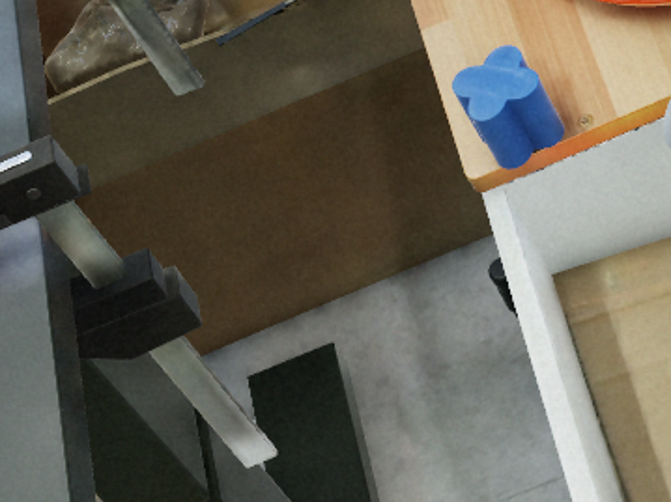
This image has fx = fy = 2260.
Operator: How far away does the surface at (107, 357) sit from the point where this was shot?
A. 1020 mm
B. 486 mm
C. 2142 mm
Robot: A.
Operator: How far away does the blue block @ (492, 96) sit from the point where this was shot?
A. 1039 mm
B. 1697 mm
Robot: A.
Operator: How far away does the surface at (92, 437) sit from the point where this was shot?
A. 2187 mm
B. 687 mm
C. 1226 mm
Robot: C.
